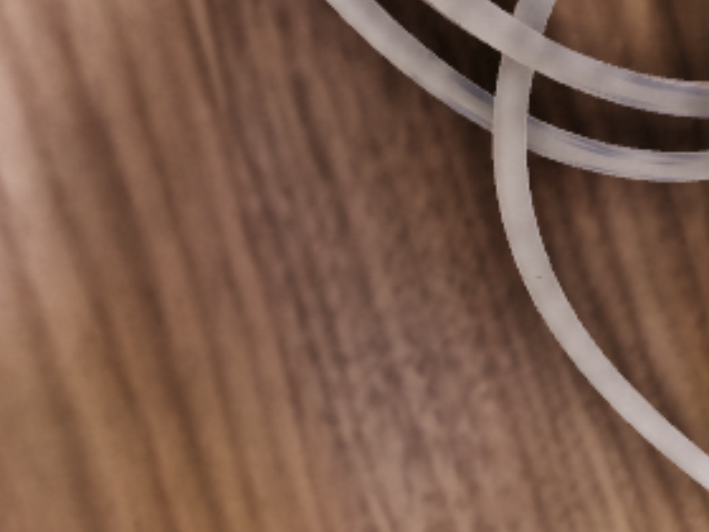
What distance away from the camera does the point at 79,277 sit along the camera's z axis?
0.14 m

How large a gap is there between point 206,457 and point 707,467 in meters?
0.09

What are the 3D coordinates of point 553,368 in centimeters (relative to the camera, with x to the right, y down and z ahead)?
(3.4, 1.7, 17.7)

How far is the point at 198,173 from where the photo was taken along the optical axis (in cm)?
14.3

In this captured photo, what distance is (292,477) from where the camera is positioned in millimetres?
166

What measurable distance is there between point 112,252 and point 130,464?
3.3 cm

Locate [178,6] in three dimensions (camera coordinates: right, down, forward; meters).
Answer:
(-0.024, -0.035, 0.134)

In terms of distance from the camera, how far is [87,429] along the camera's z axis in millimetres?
150

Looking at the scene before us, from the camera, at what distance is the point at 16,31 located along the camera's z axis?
12.8cm

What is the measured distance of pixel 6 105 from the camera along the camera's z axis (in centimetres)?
13.1

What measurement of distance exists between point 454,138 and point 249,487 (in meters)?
0.06

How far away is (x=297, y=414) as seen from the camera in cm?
16.2

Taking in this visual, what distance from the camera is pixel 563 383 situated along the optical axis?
0.588 feet

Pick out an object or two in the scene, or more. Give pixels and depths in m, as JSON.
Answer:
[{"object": "white cable", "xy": [550, 297], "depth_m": 0.162}]
